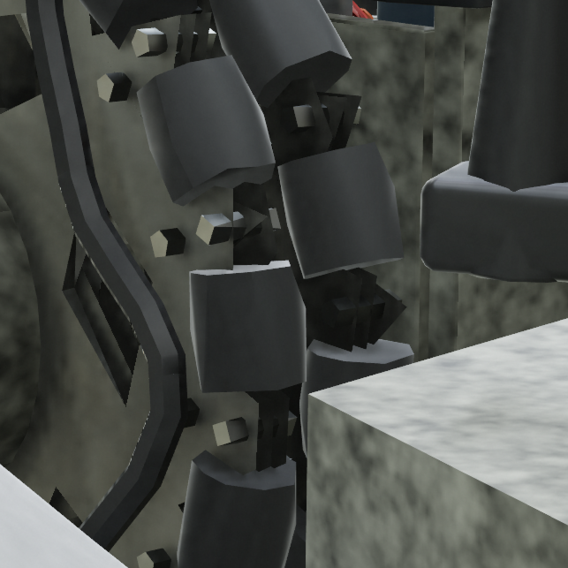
the spot at 168,210 observed depth = 527 mm
the spot at 558,39 camera range = 426 mm
proximity winner the spot at 261,427 vs the spot at 38,519 = The spot at 38,519
the spot at 37,0 distance from lens = 503 mm
the spot at 320,392 observed depth = 457 mm
the spot at 76,157 camera distance = 496 mm
the spot at 558,39 distance from the spot at 168,210 = 119 mm
est. distance the spot at 261,427 to the spot at 76,157 = 59 mm
